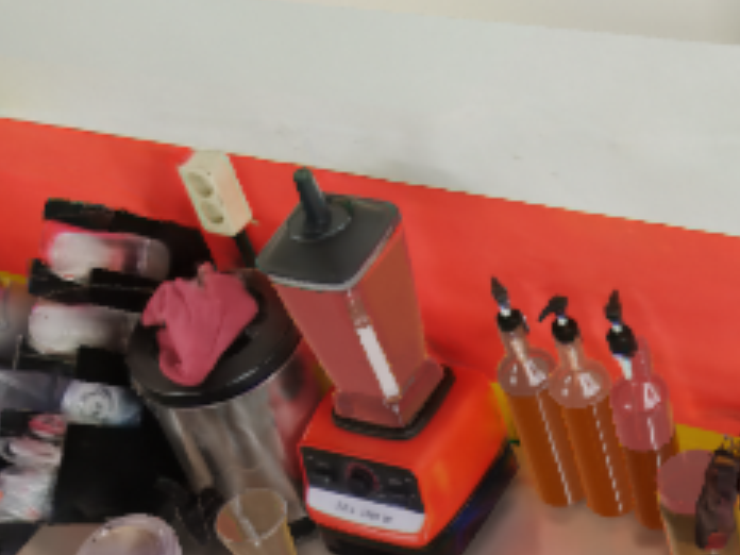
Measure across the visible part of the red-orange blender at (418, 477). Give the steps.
True span ≈ 26.7 cm
Edges: (306, 497), (516, 460)
Span in pixels = sqrt((516 - 306)^2 + (497 - 460)^2) = 213 px
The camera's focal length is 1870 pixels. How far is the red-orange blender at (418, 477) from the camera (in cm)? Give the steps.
Depth = focal length * true span / span in pixels = 1870 * 26.7 / 213 = 234.4 cm
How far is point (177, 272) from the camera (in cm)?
242.9
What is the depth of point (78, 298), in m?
2.343
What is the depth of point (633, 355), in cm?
204.7
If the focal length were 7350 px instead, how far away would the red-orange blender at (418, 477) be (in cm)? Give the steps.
Depth = focal length * true span / span in pixels = 7350 * 26.7 / 213 = 921.3 cm
